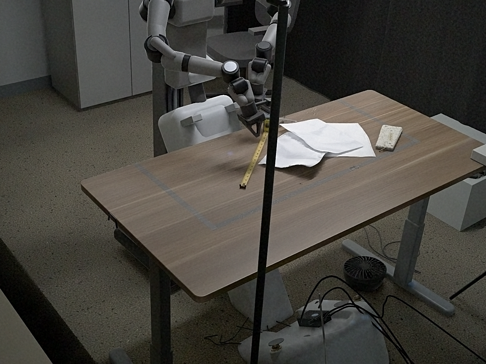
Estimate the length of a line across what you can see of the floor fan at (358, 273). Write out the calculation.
True size: about 20.4 cm
Endpoints: (342, 273), (386, 273)
Apparent size = 386 - 342 = 44 px
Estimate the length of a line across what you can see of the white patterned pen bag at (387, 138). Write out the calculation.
True size: about 7.6 cm
Endpoints: (379, 135), (396, 141)
Apparent size = sqrt((396 - 379)^2 + (141 - 135)^2) = 18 px
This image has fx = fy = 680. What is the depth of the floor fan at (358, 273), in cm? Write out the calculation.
Depth = focal length * true size / apparent size = 680 * 20.4 / 44 = 315.3 cm
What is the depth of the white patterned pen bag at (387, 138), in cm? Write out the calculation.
Depth = focal length * true size / apparent size = 680 * 7.6 / 18 = 287.1 cm
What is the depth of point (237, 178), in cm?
240.8
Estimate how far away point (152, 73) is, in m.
3.00
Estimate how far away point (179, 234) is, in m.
2.11
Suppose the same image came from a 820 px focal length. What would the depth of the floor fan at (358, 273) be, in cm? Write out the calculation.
Depth = focal length * true size / apparent size = 820 * 20.4 / 44 = 380.2 cm
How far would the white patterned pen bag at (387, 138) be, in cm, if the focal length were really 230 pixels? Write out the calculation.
Depth = focal length * true size / apparent size = 230 * 7.6 / 18 = 97.1 cm
